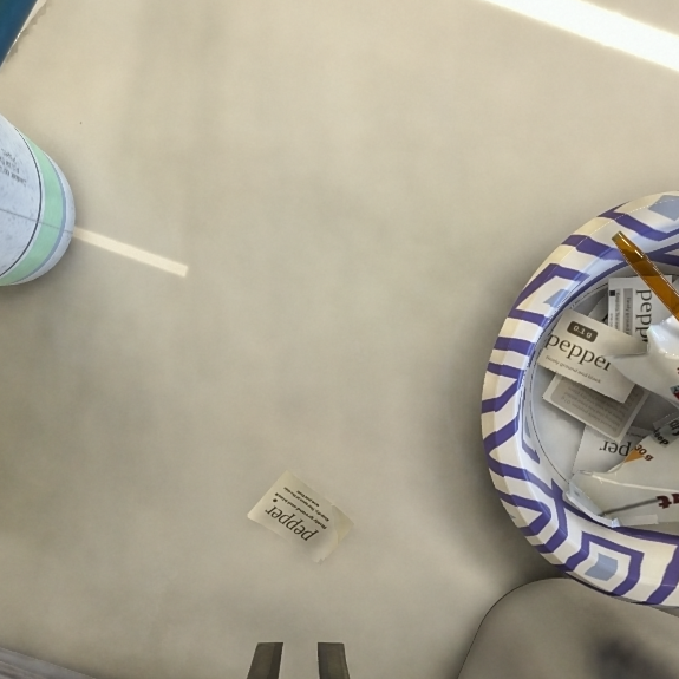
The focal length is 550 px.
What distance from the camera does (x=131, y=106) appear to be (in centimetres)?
22.6

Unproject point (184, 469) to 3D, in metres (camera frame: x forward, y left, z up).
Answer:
(0.233, 0.067, -0.056)

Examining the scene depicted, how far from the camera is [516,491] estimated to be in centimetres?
20.2

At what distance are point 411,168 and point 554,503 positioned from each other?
5.68 inches

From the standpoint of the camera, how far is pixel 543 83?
232 millimetres

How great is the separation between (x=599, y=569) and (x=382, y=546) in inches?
3.30

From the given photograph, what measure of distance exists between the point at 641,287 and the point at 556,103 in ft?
0.266

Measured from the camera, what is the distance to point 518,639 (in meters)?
0.212

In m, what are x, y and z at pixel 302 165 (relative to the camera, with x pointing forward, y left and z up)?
(0.230, 0.015, 0.070)

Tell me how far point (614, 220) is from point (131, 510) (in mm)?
220

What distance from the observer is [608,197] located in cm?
23.5

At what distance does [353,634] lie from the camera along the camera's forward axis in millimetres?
239

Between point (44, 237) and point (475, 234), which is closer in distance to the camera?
point (44, 237)

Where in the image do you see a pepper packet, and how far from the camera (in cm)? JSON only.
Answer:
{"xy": [296, 513], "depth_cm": 23.5}

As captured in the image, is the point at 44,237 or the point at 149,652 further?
the point at 149,652

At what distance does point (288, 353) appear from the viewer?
233mm

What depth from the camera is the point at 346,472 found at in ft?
0.774
